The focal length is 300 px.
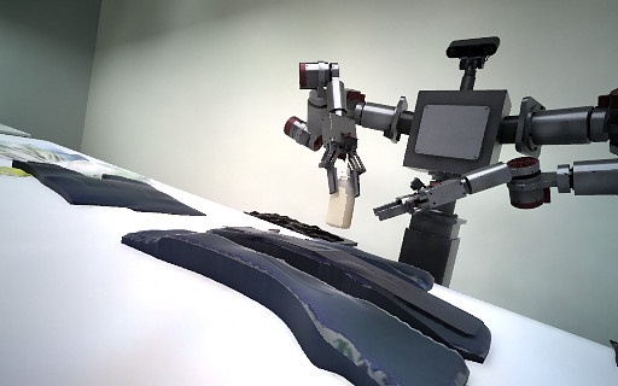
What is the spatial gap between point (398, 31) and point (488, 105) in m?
1.402

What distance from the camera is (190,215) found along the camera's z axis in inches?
34.67

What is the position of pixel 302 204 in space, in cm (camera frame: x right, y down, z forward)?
(-5.5, 9.4, 250.3)

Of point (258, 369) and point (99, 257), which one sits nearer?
point (258, 369)

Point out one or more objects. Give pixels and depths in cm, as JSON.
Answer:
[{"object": "black fabric panel", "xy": [444, 310], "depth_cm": 46.9}, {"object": "cream container", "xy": [338, 210], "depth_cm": 71.3}]

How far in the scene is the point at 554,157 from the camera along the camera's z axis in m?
1.531

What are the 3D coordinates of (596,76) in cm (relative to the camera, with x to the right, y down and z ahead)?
(137.4, -55.6, 145.5)

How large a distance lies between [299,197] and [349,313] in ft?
7.132

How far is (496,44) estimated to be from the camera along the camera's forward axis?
38.05 inches

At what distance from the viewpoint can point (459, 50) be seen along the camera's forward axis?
1032 mm

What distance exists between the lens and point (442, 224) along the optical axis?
102.1 cm

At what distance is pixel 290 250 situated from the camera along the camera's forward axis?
0.574m

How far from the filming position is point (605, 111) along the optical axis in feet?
2.543

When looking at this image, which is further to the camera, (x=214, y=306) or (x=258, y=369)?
(x=214, y=306)

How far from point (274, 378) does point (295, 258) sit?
29.2cm

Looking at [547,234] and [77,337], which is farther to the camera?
[547,234]

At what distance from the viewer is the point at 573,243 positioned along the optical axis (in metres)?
1.466

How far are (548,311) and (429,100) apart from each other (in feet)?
4.156
